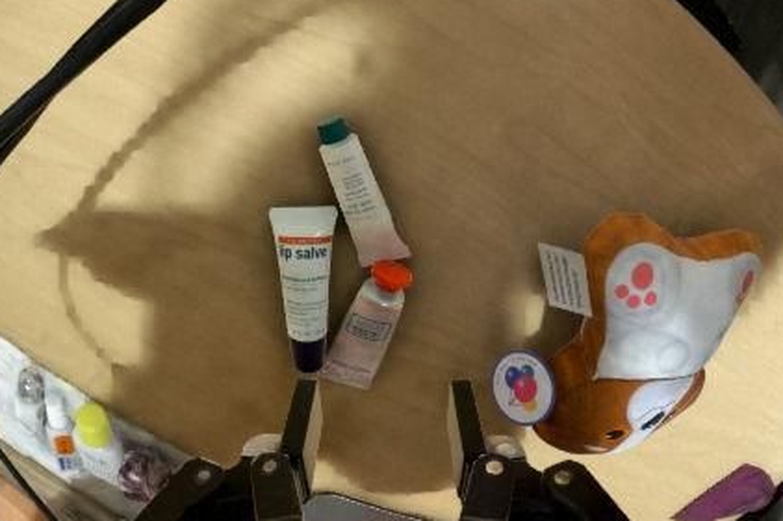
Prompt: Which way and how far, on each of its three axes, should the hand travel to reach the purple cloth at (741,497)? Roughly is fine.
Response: 35 centimeters right, 24 centimeters down, 6 centimeters forward

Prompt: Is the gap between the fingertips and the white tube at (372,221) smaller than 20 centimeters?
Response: yes

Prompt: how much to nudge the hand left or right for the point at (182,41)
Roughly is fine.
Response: 9 centimeters left

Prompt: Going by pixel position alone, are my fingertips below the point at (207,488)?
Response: no

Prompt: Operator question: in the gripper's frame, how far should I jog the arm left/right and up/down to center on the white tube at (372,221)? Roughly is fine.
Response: 1 centimeter left, 5 centimeters up

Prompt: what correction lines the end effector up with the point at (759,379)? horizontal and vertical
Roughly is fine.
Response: 27 centimeters right, 7 centimeters down

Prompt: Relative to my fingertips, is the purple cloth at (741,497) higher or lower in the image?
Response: lower

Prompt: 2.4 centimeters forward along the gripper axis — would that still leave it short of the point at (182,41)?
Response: yes

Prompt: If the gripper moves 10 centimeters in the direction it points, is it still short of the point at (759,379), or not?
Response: no

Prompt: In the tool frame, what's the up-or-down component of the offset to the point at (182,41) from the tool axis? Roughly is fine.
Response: 13 centimeters up

